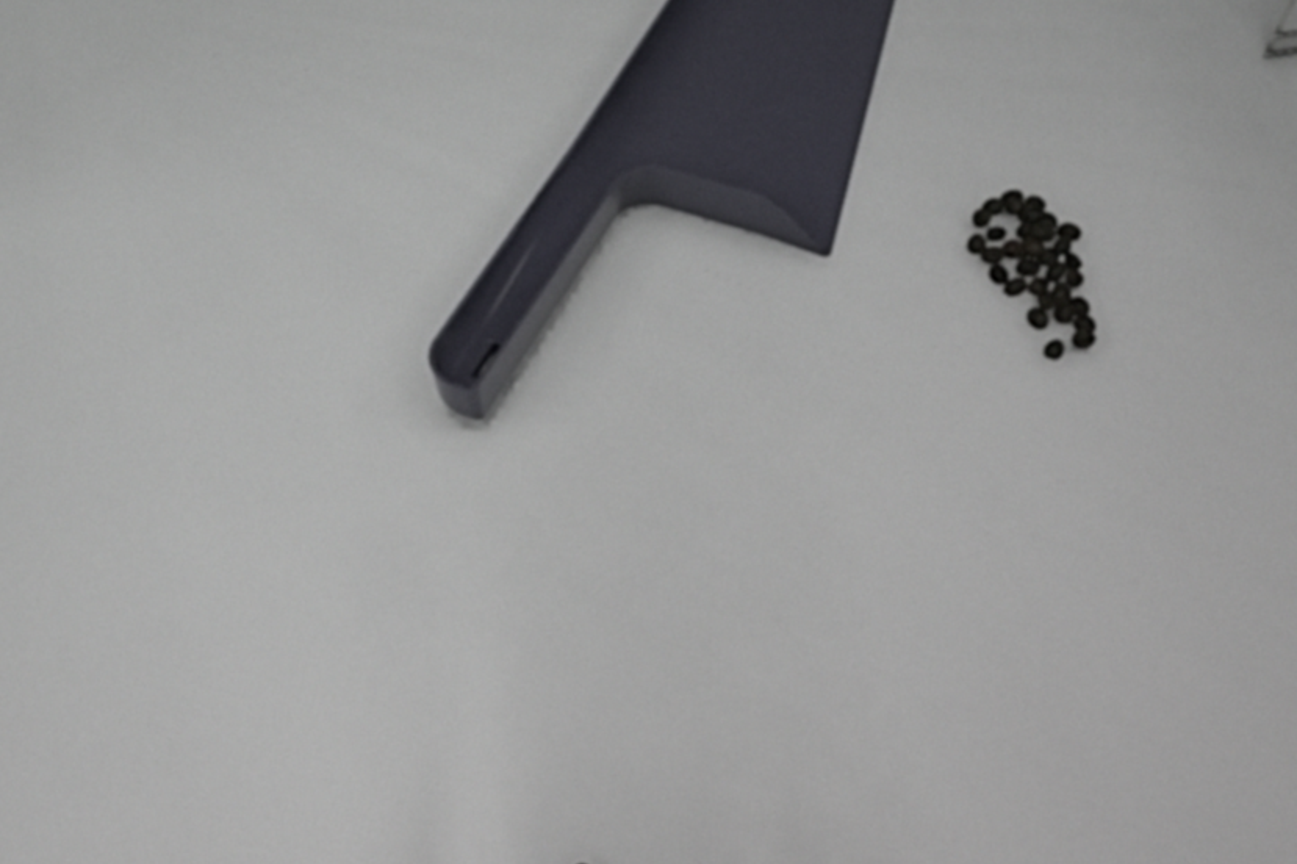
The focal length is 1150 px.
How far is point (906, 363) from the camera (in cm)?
46.0
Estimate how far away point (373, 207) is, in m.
0.523
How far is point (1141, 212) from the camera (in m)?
0.488
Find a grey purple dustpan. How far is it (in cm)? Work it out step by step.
Position in the image: (726, 49)
Endpoints: (594, 109), (801, 250)
Span in the image = √((801 − 594)² + (250 − 109)²) = 250 px
Real span ≈ 11.2 cm
Depth = focal length × real span / span in the image = 1150 × 11.2 / 250 = 51.5 cm
